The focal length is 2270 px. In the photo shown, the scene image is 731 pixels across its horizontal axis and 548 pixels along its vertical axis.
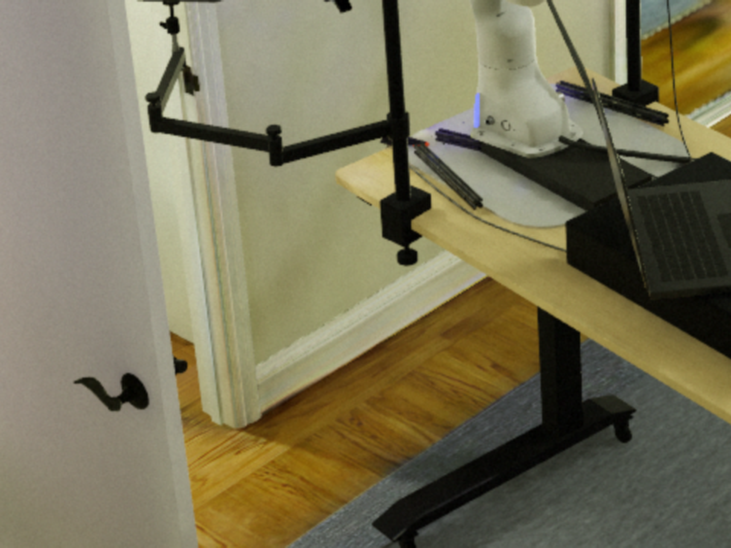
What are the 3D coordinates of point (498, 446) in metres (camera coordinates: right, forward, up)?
(0.288, 4.922, -0.374)

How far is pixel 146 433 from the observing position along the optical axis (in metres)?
3.843

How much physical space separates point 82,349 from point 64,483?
0.375 metres

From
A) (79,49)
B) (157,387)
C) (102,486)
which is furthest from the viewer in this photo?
(102,486)

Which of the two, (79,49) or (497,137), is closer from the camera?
(79,49)

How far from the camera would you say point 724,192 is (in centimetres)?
398.7

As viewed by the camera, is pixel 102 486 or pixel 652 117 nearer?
pixel 102 486

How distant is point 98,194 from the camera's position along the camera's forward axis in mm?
3624

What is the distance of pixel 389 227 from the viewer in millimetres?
4212

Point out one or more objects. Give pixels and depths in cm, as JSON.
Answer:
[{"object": "laptop", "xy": [683, 239], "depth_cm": 386.7}]

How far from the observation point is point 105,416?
3.924 metres

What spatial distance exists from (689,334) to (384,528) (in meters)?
1.152

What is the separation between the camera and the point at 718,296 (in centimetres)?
374.0

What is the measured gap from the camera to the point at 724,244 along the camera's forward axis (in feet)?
12.613

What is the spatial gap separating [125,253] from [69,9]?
418 millimetres

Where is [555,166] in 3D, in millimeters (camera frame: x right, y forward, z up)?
(354, 4246, 200)

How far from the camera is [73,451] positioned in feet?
13.347

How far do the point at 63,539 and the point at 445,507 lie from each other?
89.9 centimetres
